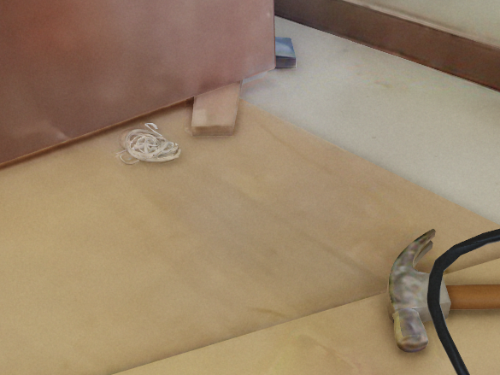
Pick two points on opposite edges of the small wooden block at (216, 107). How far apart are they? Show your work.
Physical span ≈ 6.2 cm
Endpoints: (193, 105), (237, 109)
Span in pixels = √((237 − 193)² + (109 − 105)²) = 44 px
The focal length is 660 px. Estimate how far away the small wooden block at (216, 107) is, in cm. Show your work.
Depth = focal length × physical span ÷ span in pixels = 660 × 6.2 ÷ 44 = 93.0 cm
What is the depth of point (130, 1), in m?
0.818
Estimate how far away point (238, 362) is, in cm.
61.0
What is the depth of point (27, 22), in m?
0.779
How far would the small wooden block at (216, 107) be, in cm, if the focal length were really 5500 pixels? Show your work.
Depth = focal length × physical span ÷ span in pixels = 5500 × 6.2 ÷ 44 = 775.0 cm
